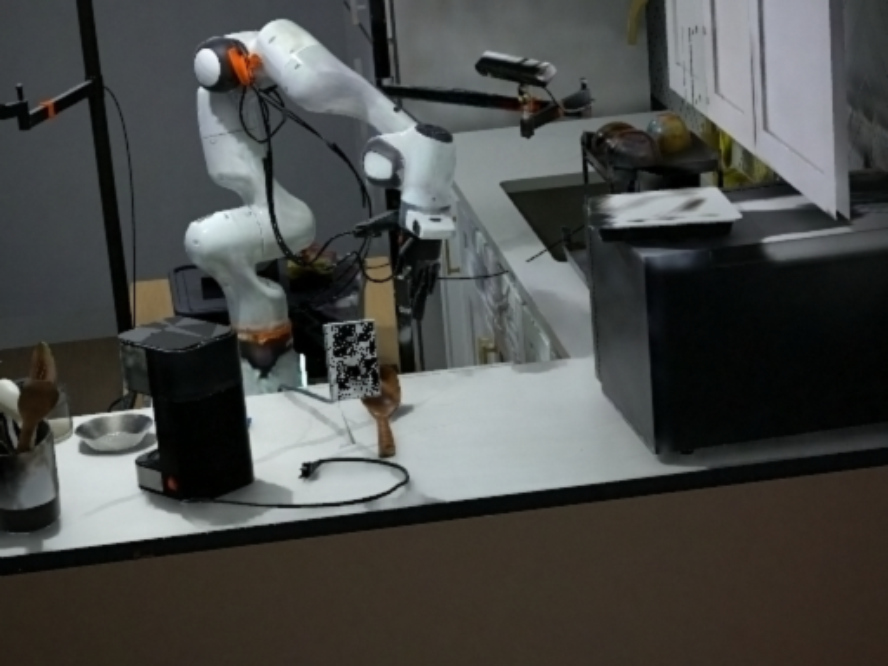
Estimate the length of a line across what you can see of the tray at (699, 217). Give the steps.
Actual size ~ 23.4 cm
Edge pixels: (588, 219), (736, 209)
Size in pixels = sqrt((736 - 588)**2 + (219 - 209)**2) = 148 px
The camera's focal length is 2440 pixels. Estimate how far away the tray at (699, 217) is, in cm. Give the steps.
Depth = focal length * actual size / size in pixels = 2440 * 23.4 / 148 = 385.8 cm
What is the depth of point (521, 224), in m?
5.31
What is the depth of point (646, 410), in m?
3.84
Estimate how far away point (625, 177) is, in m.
4.69
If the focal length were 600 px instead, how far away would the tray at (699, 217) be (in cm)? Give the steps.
Depth = focal length * actual size / size in pixels = 600 * 23.4 / 148 = 94.9 cm
